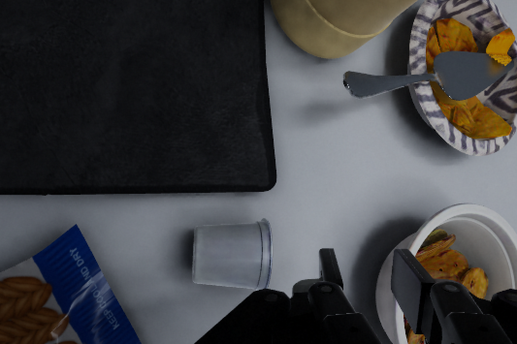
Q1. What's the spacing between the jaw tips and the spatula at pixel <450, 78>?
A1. roughly 23.2 cm

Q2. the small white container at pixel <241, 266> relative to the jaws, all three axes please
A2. left 6.4 cm; down 2.1 cm; forward 4.1 cm

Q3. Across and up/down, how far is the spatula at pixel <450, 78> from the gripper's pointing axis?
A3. right 10.5 cm; up 9.5 cm

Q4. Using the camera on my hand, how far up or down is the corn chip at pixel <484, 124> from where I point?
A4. up 5.5 cm

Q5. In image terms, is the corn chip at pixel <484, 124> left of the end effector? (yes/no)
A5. no

